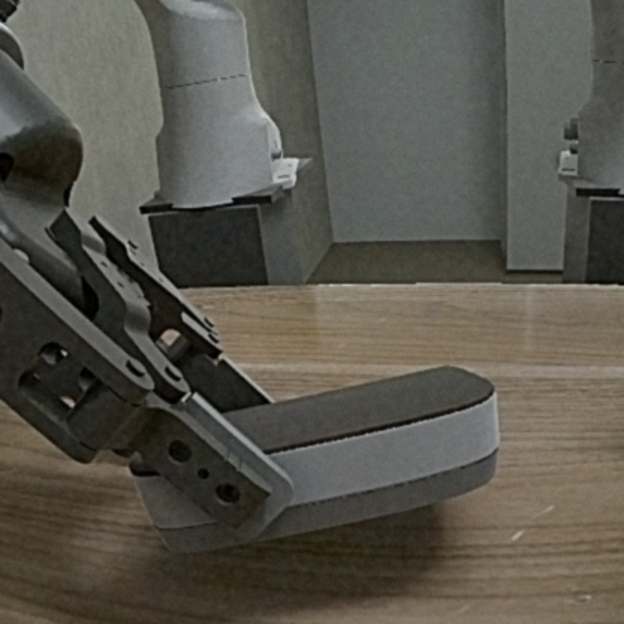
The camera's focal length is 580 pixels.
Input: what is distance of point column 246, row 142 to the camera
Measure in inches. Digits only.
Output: 25.6
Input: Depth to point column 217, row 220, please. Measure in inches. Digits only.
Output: 25.9
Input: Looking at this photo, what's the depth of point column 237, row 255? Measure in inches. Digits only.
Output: 26.5
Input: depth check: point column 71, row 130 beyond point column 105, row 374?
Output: yes
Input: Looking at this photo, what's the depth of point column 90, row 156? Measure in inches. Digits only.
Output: 47.1
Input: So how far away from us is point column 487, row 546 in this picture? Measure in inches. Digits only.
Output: 7.3
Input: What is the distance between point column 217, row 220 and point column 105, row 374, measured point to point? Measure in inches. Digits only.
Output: 21.9
